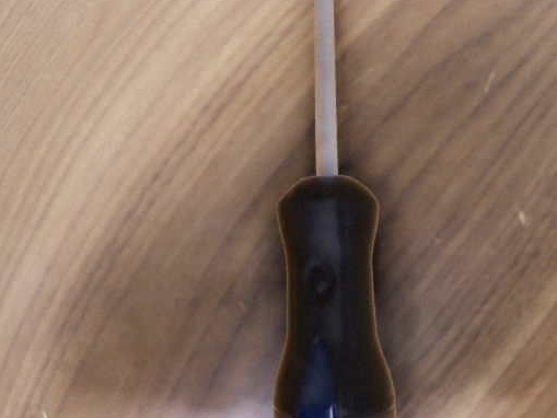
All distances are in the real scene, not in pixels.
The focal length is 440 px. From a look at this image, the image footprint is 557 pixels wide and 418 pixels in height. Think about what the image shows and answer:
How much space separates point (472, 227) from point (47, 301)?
0.149 metres

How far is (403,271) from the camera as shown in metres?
0.129

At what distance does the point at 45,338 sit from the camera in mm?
145

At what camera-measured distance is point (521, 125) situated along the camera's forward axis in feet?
0.422

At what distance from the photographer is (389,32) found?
0.454 feet

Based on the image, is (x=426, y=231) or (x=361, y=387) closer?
(x=361, y=387)

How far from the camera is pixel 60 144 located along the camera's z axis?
15.2cm

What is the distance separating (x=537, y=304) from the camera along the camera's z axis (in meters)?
0.121

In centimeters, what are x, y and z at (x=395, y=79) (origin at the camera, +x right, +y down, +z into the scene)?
(3.7, -4.3, 13.6)

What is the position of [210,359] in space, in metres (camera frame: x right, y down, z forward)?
(-0.023, 0.047, 0.135)

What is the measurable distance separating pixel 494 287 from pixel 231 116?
100mm

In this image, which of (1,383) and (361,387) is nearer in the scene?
(361,387)

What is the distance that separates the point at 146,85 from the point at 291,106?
53mm

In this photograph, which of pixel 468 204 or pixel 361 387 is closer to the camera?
pixel 361 387

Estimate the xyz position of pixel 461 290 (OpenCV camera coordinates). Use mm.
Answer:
(56, 24, 126)

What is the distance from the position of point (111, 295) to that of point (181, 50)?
8.7cm

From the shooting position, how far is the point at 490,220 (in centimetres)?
12.7

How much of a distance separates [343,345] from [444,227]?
53 mm

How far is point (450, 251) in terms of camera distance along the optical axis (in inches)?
5.02

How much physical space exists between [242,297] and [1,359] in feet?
0.350

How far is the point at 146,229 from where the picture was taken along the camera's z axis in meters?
0.142
